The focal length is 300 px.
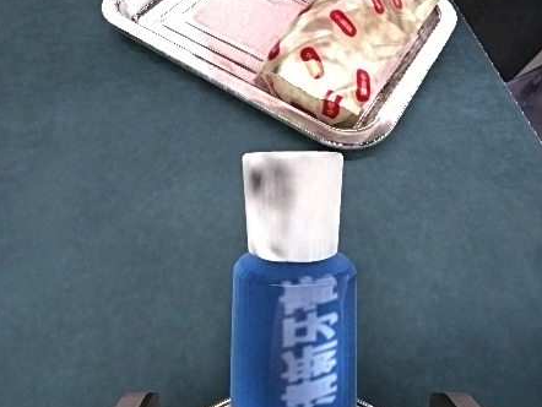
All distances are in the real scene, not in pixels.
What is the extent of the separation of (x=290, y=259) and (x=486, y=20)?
46.7cm

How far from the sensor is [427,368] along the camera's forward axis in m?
0.156

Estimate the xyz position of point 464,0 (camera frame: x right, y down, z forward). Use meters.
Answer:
(0.258, -0.274, 0.381)

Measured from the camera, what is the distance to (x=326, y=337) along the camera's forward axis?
0.078 meters

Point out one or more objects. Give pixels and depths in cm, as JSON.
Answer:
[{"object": "wrapped bread loaf", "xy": [331, 63], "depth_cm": 17.1}]

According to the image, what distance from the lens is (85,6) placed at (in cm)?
25.3

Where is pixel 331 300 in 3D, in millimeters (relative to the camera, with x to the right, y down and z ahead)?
(15, 23, 76)

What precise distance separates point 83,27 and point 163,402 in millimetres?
284

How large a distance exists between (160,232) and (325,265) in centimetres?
12.7

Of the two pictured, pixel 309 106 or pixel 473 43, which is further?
pixel 473 43

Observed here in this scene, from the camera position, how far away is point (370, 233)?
0.180 metres

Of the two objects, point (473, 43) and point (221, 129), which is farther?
point (473, 43)

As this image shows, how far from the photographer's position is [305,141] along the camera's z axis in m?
0.203

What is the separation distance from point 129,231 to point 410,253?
165mm

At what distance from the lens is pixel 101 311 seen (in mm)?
164

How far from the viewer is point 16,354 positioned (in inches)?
6.15

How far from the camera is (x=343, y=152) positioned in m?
0.200

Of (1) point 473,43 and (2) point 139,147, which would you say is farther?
(1) point 473,43
